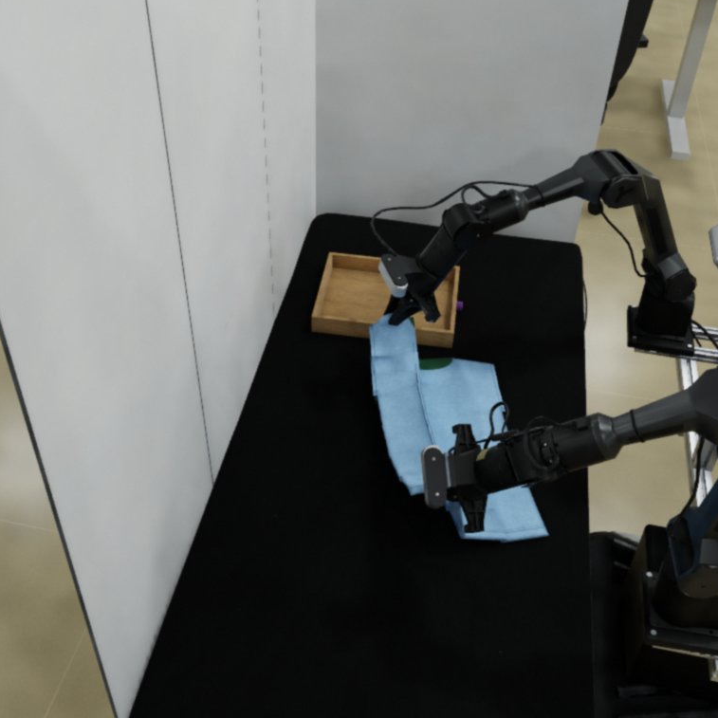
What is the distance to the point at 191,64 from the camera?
1094mm

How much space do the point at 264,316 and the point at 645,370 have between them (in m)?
1.495

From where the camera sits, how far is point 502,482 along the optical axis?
1160 mm

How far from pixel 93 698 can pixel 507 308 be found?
3.964 feet

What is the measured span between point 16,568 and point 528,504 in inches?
52.59

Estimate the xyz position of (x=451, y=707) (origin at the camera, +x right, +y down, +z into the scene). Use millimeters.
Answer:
(123, 460, 1251)

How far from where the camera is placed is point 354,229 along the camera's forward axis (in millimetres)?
2020

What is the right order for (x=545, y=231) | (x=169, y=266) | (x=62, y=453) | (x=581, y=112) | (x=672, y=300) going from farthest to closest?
(x=545, y=231) > (x=581, y=112) > (x=672, y=300) > (x=169, y=266) > (x=62, y=453)

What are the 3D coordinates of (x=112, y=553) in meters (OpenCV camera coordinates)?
(-0.292, 0.228, 1.082)

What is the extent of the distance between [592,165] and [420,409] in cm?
49.1

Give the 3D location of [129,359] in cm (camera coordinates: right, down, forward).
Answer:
(-26.8, -0.1, 104.8)

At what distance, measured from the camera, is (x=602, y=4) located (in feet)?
5.416

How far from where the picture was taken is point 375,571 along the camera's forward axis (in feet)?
4.572

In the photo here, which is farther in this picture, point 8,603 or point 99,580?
point 8,603

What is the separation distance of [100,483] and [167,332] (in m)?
0.239

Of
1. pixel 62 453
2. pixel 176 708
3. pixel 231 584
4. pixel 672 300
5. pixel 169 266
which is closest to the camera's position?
pixel 62 453

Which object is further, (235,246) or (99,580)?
(235,246)

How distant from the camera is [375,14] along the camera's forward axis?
1.737m

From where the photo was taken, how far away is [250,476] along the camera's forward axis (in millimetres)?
1512

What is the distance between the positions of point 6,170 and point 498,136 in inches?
53.32

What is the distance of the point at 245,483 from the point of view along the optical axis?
1502 millimetres

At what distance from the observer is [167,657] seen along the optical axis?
1.284 metres
